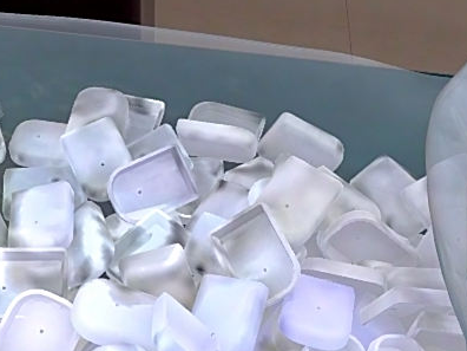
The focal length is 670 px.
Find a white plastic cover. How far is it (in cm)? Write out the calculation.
Location: (235, 145)
Endpoints: (178, 135), (256, 147)
Span in pixels = √((256 − 178)² + (147 − 135)²) = 79 px
True span ≈ 3.1 cm
Depth = focal length × true span / span in pixels = 670 × 3.1 / 79 = 26.3 cm
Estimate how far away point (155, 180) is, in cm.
25.1
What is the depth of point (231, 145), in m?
0.258
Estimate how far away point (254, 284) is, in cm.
20.6
